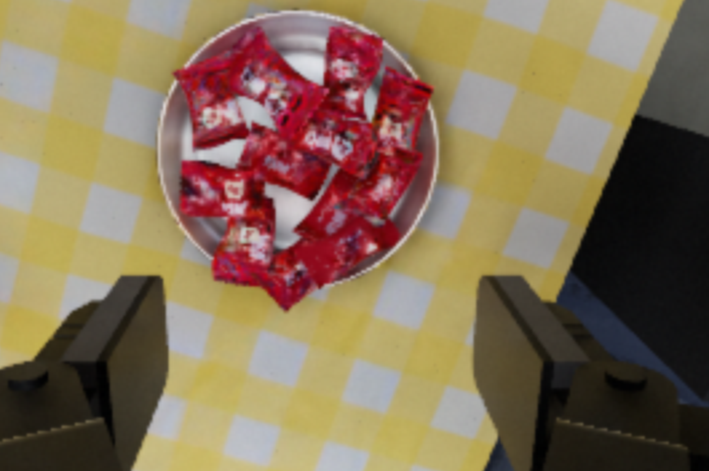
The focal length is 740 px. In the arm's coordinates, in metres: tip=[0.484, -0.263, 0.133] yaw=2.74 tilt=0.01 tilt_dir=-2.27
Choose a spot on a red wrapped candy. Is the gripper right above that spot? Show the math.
Red wrapped candy: at (252, 54)
Spot straight below the gripper: (312, 132)
Gap right in the image ≈ -0.029 m
Gap up in the image ≈ 0.037 m
Image right, in the arm's axes = (cos(yaw), sin(yaw)) = (cos(2.74), sin(2.74)) = (-0.920, 0.391)
Image up, in the arm's axes = (-sin(yaw), cos(yaw)) = (-0.391, -0.920)
Move = gap right · image right + gap up · image up = -0.029 · (-0.920, 0.391) + 0.037 · (-0.391, -0.920) = (0.012, -0.045) m
Goal = tip + move = (0.484, -0.263) + (0.012, -0.045) = (0.496, -0.308) m
Distance to move = √(0.012² + (-0.045)²) = 0.047 m
Lined up (within 0.02 m)? 0.047 ≥ 0.02, so no
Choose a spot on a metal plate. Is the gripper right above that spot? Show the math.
Metal plate: at (167, 159)
Spot straight below the gripper: (312, 132)
Gap right in the image ≈ -0.073 m
Gap up in the image ≈ -0.013 m
Image right, in the arm's axes = (cos(yaw), sin(yaw)) = (cos(2.74), sin(2.74)) = (-0.920, 0.391)
Image up, in the arm's axes = (-sin(yaw), cos(yaw)) = (-0.391, -0.920)
Move = gap right · image right + gap up · image up = -0.073 · (-0.920, 0.391) + (-0.013) · (-0.391, -0.920) = (0.072, -0.017) m
Goal = tip + move = (0.484, -0.263) + (0.072, -0.017) = (0.556, -0.280) m
Distance to move = √(0.072² + (-0.017)²) = 0.074 m
Lined up (within 0.02 m)? 0.074 ≥ 0.02, so no
